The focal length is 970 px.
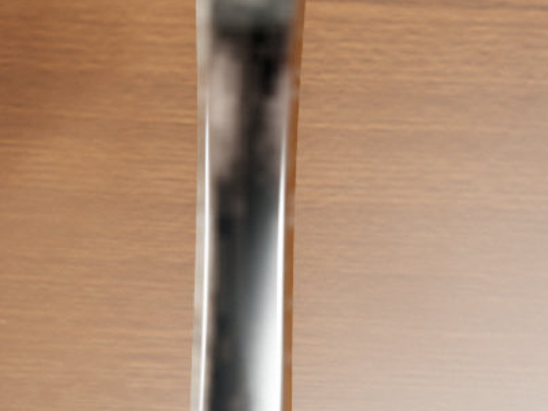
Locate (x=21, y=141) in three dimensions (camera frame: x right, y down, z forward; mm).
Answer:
(-46, -12, 174)

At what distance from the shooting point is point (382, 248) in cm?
18.3

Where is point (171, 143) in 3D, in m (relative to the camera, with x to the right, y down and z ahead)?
(-0.018, -0.011, 0.175)

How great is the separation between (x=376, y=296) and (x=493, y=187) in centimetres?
3.0

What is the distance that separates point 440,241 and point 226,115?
117 mm

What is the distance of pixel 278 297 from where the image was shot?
7.8 centimetres

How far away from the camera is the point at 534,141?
17.6 cm

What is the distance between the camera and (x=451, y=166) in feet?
0.58

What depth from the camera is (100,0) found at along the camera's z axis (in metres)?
0.16

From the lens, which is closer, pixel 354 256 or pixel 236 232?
pixel 236 232

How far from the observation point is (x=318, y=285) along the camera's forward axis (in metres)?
0.19

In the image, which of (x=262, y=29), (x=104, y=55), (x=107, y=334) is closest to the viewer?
(x=262, y=29)

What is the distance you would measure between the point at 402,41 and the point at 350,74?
0.01m

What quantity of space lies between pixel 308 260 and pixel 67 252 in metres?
0.05

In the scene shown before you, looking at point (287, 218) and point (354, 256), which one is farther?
point (354, 256)

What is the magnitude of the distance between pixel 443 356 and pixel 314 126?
5.5 cm

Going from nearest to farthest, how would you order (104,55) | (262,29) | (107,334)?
(262,29) < (104,55) < (107,334)

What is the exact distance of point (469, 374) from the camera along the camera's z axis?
194 mm

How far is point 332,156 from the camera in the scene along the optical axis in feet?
0.58

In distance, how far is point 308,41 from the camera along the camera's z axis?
0.551ft

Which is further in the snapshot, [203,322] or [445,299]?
[445,299]

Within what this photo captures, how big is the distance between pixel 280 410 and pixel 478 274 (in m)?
0.11

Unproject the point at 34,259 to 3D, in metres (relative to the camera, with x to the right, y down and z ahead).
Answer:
(-0.046, 0.010, 0.183)
